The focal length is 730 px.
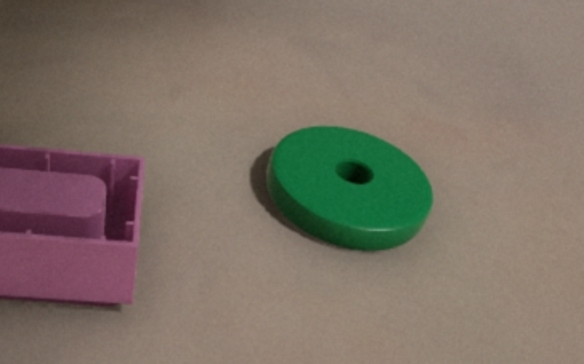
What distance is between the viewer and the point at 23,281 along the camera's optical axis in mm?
159

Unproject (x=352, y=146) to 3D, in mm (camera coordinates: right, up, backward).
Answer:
(18, 11, -228)

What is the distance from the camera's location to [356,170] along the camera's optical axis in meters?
0.224

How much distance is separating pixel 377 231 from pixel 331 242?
1.3 centimetres

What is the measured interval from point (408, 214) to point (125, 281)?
0.276 ft

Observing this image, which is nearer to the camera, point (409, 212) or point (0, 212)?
point (0, 212)

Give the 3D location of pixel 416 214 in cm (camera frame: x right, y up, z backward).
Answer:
(3.4, -0.9, -20.9)

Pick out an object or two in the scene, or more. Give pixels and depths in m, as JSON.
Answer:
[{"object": "green disc", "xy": [350, 185], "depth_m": 0.212}]

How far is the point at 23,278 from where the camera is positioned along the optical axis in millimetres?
158

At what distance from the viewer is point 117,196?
0.608 feet

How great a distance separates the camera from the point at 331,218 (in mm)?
200

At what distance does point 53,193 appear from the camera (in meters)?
0.163

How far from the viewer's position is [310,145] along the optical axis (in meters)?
0.223

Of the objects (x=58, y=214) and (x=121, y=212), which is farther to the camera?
(x=121, y=212)

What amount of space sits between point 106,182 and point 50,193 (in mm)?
21

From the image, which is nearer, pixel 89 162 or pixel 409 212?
pixel 89 162

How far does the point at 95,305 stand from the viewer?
0.170 m

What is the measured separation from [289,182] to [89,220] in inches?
2.54
